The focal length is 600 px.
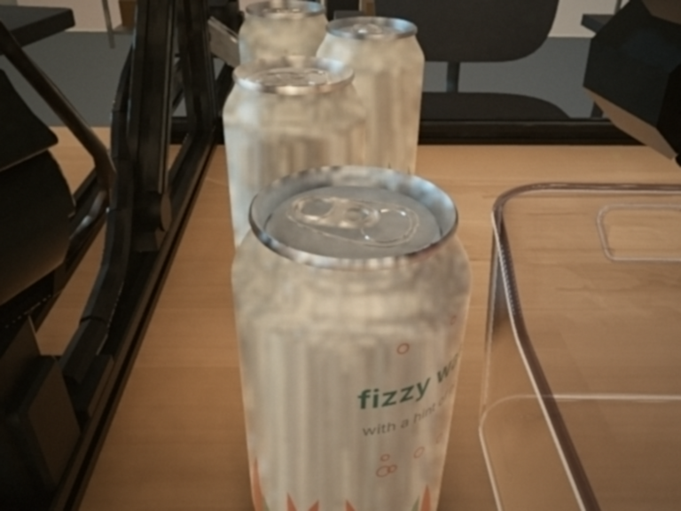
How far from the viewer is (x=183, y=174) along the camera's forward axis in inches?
17.02

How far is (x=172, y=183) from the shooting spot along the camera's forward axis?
41.2cm

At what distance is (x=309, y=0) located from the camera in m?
0.748

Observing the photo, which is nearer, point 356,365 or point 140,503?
point 356,365

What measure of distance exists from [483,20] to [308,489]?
151.6 cm

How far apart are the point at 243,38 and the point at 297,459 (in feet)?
1.038

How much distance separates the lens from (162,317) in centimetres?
31.6

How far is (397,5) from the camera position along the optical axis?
58.01 inches

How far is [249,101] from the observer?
256 millimetres

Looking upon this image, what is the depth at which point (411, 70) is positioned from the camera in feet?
1.148

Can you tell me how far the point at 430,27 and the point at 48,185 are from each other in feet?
4.826

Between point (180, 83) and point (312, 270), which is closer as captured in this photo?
point (312, 270)

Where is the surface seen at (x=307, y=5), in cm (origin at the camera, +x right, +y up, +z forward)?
(-2.4, 17.8, 42.9)

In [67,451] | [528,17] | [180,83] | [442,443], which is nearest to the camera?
[442,443]

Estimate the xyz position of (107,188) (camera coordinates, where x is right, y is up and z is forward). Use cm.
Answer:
(-8.9, 2.6, 23.1)

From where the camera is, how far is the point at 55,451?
20.2 cm

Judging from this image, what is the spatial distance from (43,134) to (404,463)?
0.429ft
